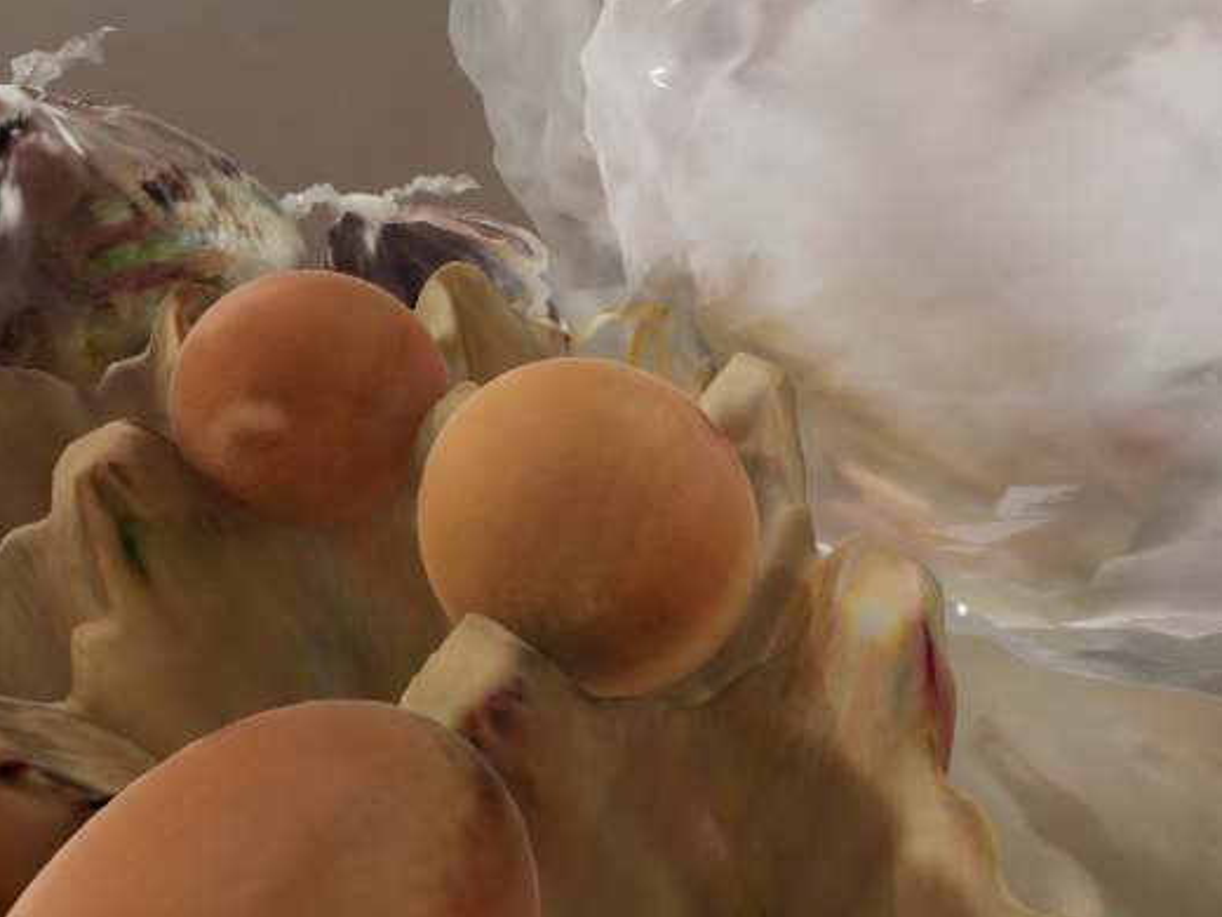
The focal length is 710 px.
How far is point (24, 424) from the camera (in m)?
0.136
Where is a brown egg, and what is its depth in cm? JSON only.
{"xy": [532, 462], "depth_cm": 7.5}
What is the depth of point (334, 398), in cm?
10.0
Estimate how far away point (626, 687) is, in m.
0.089
